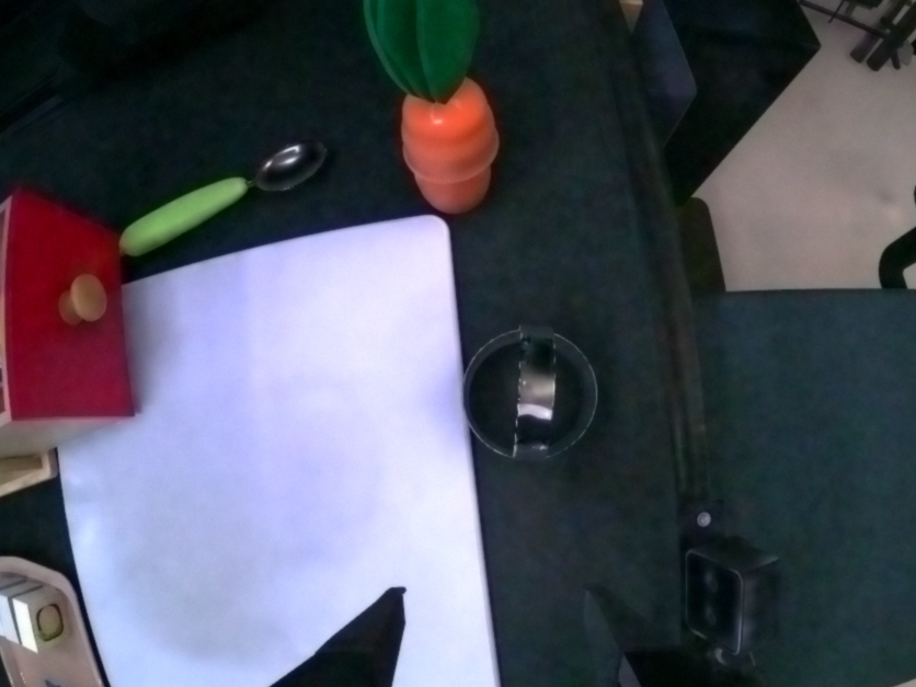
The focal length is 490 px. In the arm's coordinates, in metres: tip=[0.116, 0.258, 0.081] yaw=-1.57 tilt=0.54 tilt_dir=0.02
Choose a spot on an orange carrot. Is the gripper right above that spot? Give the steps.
Orange carrot: pixel (434, 64)
Spot straight below the gripper: (496, 509)
Gap right in the image ≈ -0.020 m
Gap up in the image ≈ 0.159 m
Image right, in the arm's axes = (cos(yaw), sin(yaw)) = (cos(-1.57), sin(-1.57)) = (0.001, -1.000)
Image up, in the arm's axes = (-sin(yaw), cos(yaw)) = (1.000, 0.001)
Move = gap right × image right + gap up × image up = -0.020 × (0.001, -1.000) + 0.159 × (1.000, 0.001) = (0.159, 0.020) m
Goal = tip + move = (0.116, 0.258) + (0.159, 0.020) = (0.275, 0.278) m
Distance to move = √(0.159² + 0.020²) = 0.160 m
Lined up (within 0.02 m)? 0.160 ≥ 0.02, so no
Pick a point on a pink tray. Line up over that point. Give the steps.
Pink tray: pixel (76, 672)
Spot straight below the gripper: (496, 509)
Gap right in the image ≈ -0.311 m
Gap up in the image ≈ -0.147 m
Image right, in the arm's axes = (cos(yaw), sin(yaw)) = (cos(-1.57), sin(-1.57)) = (0.001, -1.000)
Image up, in the arm's axes = (-sin(yaw), cos(yaw)) = (1.000, 0.001)
Move = gap right × image right + gap up × image up = -0.311 × (0.001, -1.000) + (-0.147) × (1.000, 0.001) = (-0.147, 0.311) m
Goal = tip + move = (0.116, 0.258) + (-0.147, 0.311) = (-0.031, 0.569) m
Distance to move = √((-0.147)² + 0.311²) = 0.344 m
Lined up before moving (within 0.02 m)? 0.344 ≥ 0.02, so no
